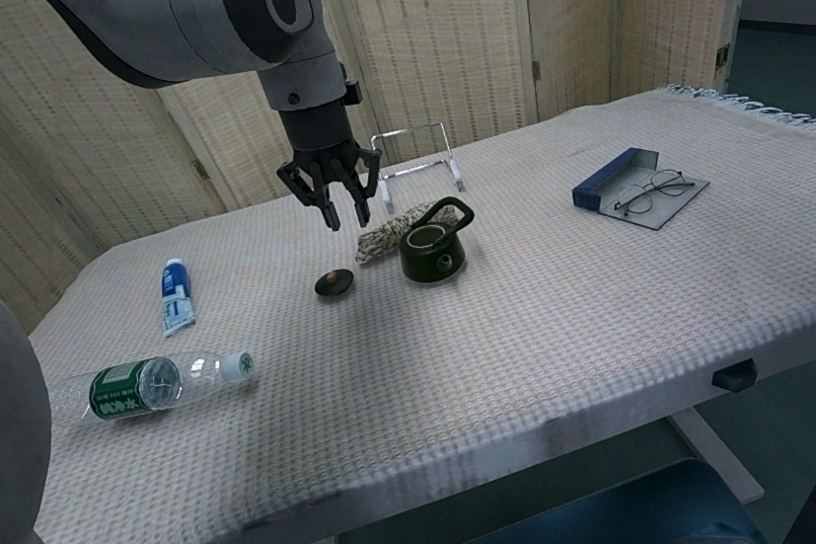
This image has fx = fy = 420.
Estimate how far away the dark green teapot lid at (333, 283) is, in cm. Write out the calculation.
Real size ≈ 6.0 cm
Endpoints: (315, 292), (353, 274)
Apparent size = √((353 - 315)² + (292 - 274)²) = 42 px
Depth = focal length · real size / apparent size = 420 · 6.0 / 42 = 60.0 cm
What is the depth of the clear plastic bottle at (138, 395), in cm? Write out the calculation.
Real size ≈ 6.2 cm
Endpoints: (131, 362), (142, 414)
Apparent size = √((142 - 131)² + (414 - 362)²) = 53 px
Depth = focal length · real size / apparent size = 420 · 6.2 / 53 = 49.1 cm
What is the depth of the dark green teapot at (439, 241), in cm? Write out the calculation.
Real size ≈ 13.6 cm
Endpoints: (405, 276), (472, 209)
Apparent size = √((472 - 405)² + (276 - 209)²) = 95 px
Depth = focal length · real size / apparent size = 420 · 13.6 / 95 = 60.1 cm
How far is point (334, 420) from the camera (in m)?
0.444
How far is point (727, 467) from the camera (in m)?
0.998
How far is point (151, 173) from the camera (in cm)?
97.1
